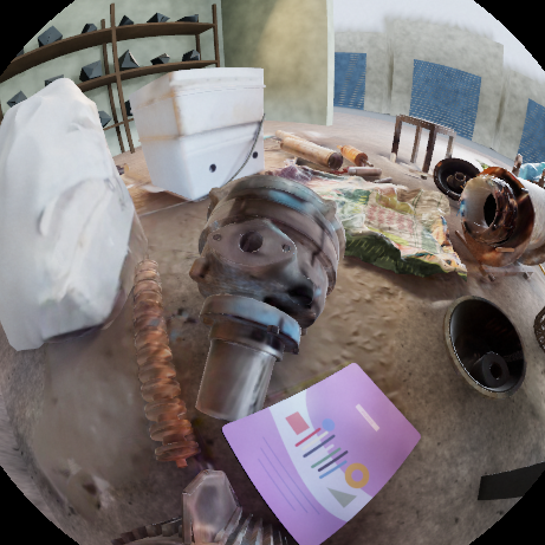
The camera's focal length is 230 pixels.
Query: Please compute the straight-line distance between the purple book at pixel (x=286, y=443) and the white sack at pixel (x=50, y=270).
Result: I get 50.4 cm.
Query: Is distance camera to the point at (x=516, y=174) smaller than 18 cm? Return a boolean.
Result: false
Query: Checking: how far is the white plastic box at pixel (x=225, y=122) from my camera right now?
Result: Estimated at 72.5 cm.
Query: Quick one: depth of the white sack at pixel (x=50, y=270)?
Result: 30.8 cm or so.
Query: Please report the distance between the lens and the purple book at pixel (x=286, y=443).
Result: Somewhere near 20.6 cm.
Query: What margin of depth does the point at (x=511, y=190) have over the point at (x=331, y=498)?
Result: 17.7 cm more distance.
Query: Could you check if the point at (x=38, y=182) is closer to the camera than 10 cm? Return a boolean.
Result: false
